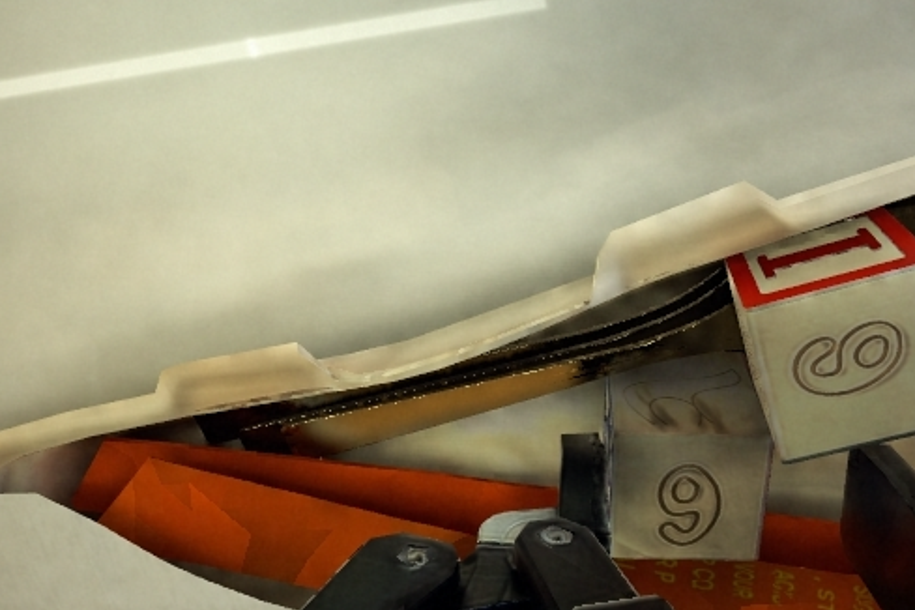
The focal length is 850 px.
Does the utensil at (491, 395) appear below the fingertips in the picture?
no
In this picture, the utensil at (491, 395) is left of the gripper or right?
left
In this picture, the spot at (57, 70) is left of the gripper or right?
left
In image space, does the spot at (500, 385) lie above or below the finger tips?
above
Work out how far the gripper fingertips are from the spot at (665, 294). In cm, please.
~4.1 cm
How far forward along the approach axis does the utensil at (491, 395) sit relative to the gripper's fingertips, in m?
~0.015 m
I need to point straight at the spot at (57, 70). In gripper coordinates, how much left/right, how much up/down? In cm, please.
left 12.8 cm, up 7.9 cm
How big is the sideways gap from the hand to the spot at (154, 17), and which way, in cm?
left 10.7 cm
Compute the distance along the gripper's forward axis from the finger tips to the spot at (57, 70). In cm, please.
~1.4 cm
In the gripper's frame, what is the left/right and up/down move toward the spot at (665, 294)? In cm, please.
left 0.7 cm, up 3.2 cm
